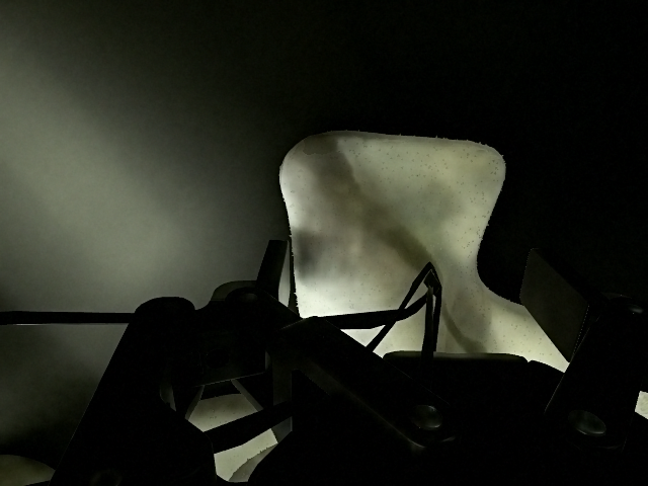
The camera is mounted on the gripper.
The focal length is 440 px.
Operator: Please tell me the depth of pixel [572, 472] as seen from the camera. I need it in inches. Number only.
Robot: 2.8
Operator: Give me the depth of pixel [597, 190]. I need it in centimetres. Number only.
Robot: 17.8
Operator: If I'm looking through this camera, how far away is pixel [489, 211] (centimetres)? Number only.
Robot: 16.7
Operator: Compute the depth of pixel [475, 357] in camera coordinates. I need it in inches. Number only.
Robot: 3.9
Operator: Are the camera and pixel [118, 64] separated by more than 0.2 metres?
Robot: No
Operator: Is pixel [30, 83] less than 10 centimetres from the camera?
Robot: No
